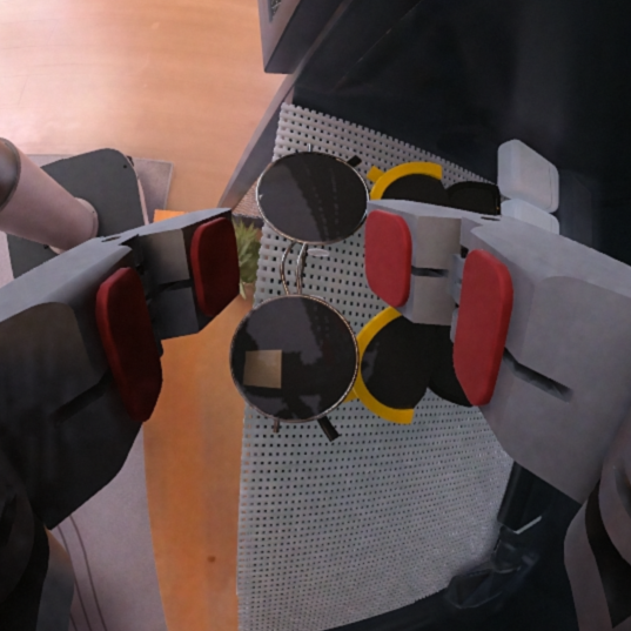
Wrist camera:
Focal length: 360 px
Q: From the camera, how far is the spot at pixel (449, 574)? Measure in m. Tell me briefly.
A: About 0.255 m.
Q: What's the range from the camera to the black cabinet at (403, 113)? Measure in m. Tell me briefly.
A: 0.196 m or so.
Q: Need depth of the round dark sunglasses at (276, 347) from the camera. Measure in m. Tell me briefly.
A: About 0.135 m from the camera.
